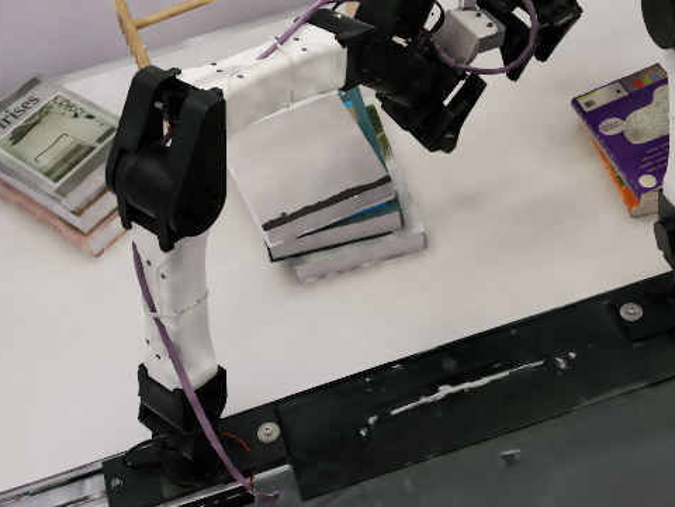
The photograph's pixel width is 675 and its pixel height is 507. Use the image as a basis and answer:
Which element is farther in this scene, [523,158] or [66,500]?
[523,158]

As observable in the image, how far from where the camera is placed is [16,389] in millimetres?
1300

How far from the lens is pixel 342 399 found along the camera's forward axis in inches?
47.81

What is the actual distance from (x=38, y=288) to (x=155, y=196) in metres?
0.552

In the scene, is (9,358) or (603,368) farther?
(9,358)

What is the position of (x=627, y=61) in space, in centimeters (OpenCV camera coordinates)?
(42.2, -27.9, 152.3)

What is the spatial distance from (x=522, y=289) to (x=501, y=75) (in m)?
0.399

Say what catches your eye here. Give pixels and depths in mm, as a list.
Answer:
- teal book (383, 223): 1314 mm
- pink book (106, 228): 1417 mm
- grey book (30, 133): 1433 mm
- wooden rack (137, 44): 1408 mm

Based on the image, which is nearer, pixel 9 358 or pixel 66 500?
pixel 66 500

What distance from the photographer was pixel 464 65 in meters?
1.163

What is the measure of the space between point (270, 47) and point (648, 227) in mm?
589

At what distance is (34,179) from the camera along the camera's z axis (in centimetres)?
137.5

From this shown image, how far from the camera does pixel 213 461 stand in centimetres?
115.2

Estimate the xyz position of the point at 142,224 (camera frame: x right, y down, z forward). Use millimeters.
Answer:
(-176, -26, 959)

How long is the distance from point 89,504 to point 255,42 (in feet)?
2.632

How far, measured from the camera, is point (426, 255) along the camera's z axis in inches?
52.84

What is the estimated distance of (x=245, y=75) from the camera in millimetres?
943

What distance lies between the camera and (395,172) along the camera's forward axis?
1.392 m
